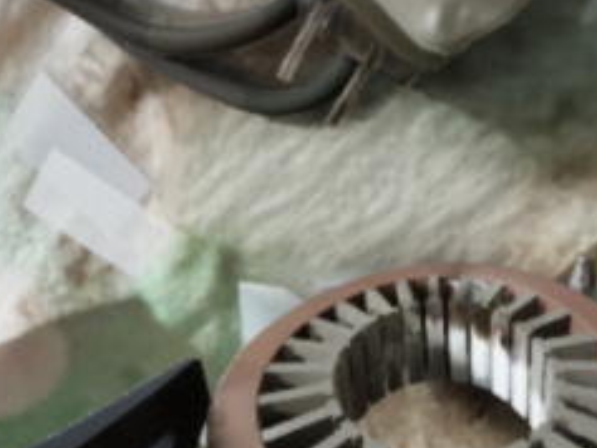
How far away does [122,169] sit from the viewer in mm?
154

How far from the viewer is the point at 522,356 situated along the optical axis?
0.328 feet

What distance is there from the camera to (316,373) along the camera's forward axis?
10.2cm

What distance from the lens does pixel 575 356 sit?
9.2 cm

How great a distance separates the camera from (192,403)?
11.1cm
